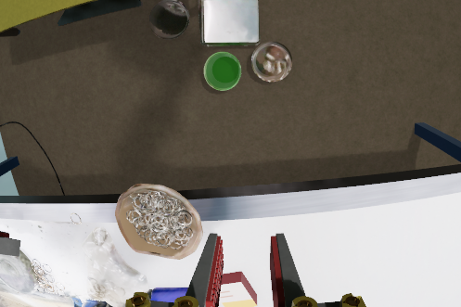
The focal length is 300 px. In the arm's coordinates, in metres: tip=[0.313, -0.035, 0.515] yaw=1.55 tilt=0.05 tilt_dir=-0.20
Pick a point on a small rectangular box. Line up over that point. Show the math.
Small rectangular box: at (232, 296)
Where the gripper would land: (251, 97)
Error right in the image ≈ -0.027 m
Error up in the image ≈ -0.217 m
Image right, in the arm's axes = (cos(yaw), sin(yaw)) = (cos(1.55), sin(1.55)) = (0.021, 1.000)
Image up, in the arm's axes = (-sin(yaw), cos(yaw)) = (-1.000, 0.021)
Move = error right × image right + error up × image up = -0.027 × (0.021, 1.000) + (-0.217) × (-1.000, 0.021) = (0.216, -0.032) m
Goal = tip + move = (0.313, -0.035) + (0.216, -0.032) = (0.529, -0.067) m
Length of the move = √(0.216² + (-0.032)²) = 0.218 m
Lined up to begin with (within 0.02 m)? 0.218 ≥ 0.02, so no
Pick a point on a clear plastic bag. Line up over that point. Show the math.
Clear plastic bag: at (108, 283)
Where the gripper would land: (251, 97)
Error right in the image ≈ -0.226 m
Error up in the image ≈ -0.225 m
Image right, in the arm's axes = (cos(yaw), sin(yaw)) = (cos(1.55), sin(1.55)) = (0.021, 1.000)
Image up, in the arm's axes = (-sin(yaw), cos(yaw)) = (-1.000, 0.021)
Move = error right × image right + error up × image up = -0.226 × (0.021, 1.000) + (-0.225) × (-1.000, 0.021) = (0.220, -0.231) m
Goal = tip + move = (0.313, -0.035) + (0.220, -0.231) = (0.533, -0.266) m
Length of the move = √(0.220² + (-0.231)²) = 0.319 m
Lined up to begin with (within 0.02 m)? 0.319 ≥ 0.02, so no
